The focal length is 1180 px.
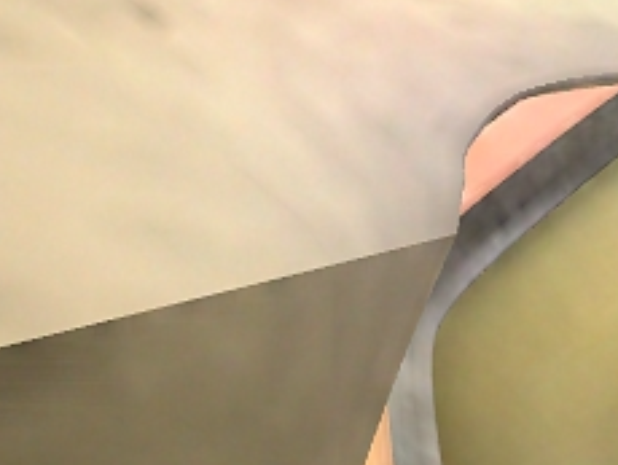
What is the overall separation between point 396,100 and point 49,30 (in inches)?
1.65

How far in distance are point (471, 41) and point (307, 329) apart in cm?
7.0

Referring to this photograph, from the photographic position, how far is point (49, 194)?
11.2cm

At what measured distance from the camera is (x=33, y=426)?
9.0 cm

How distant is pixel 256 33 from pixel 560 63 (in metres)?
0.049

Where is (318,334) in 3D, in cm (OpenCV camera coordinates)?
(0.1, 1.0, 11.8)

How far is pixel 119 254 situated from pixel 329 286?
2.2 centimetres

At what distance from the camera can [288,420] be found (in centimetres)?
11.6

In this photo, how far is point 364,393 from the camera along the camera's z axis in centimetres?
12.6

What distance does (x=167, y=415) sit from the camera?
4.00 inches

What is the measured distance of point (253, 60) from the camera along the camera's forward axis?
145 millimetres

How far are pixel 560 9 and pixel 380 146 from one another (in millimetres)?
69

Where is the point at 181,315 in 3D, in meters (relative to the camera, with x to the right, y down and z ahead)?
(-0.011, 0.007, 0.104)

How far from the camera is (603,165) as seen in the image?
18.9cm

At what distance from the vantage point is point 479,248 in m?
0.177

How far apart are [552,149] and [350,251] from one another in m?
0.075

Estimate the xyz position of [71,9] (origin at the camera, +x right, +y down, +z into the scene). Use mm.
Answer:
(-28, -26, 143)

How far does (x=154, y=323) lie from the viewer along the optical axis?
0.333 ft
